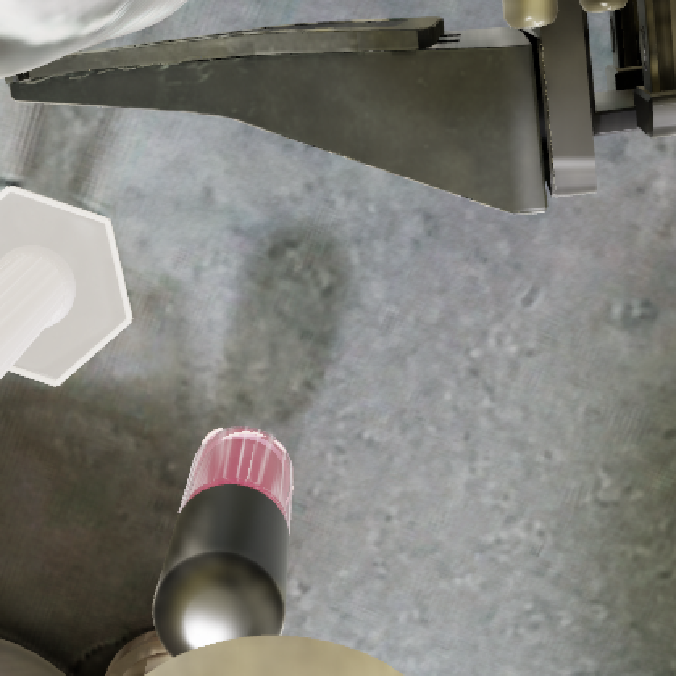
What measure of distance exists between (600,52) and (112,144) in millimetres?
114

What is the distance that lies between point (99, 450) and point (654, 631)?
5.70 inches

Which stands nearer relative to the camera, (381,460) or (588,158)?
(588,158)

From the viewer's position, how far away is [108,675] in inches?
14.34

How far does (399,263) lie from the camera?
1.141 ft

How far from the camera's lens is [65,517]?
1.185 ft

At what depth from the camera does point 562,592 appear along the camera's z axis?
0.367 m

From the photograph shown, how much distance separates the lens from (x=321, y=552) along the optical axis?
1.193 feet

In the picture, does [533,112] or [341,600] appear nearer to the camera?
[533,112]

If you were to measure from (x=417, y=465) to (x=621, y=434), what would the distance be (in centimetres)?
5.0

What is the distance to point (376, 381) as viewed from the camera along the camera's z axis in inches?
13.94

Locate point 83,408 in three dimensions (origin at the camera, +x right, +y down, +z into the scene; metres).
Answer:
(-0.062, 0.017, 0.355)

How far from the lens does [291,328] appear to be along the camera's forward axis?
0.351m

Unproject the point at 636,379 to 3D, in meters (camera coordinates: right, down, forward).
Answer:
(0.071, 0.010, 0.355)

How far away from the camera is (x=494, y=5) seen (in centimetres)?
33.5

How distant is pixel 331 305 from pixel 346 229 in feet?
0.061

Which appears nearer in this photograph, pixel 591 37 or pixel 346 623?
pixel 591 37

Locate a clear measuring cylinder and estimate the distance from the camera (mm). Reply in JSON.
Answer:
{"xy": [39, 304], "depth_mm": 311}
